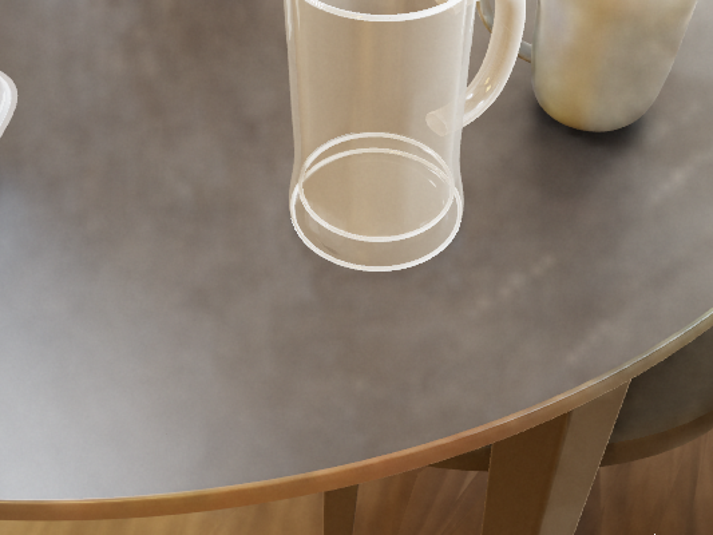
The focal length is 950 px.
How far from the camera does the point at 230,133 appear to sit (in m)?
0.572

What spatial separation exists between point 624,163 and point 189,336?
27.0cm

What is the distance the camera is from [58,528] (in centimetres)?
119.6

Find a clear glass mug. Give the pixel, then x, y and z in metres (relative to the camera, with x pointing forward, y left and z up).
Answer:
(400, 195), at (0.464, -0.022, 0.035)

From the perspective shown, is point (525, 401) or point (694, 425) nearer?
point (525, 401)

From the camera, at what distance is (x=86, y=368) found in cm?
45.8

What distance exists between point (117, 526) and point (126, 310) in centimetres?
79.9

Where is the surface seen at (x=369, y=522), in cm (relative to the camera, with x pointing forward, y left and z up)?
(119.9, -1.7, -32.1)

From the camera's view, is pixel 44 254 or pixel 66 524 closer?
pixel 44 254

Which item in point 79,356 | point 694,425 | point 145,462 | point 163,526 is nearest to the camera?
point 145,462

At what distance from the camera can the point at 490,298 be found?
19.18 inches

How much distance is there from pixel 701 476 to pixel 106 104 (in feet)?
3.156

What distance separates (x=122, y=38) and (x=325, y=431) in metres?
0.334

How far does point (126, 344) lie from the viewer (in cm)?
46.8

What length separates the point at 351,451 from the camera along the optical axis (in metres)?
0.428

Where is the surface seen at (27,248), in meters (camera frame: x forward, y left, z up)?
(0.510, 0.175, 0.010)

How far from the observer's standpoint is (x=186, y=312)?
18.94 inches

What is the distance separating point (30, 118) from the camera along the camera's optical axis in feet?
1.904
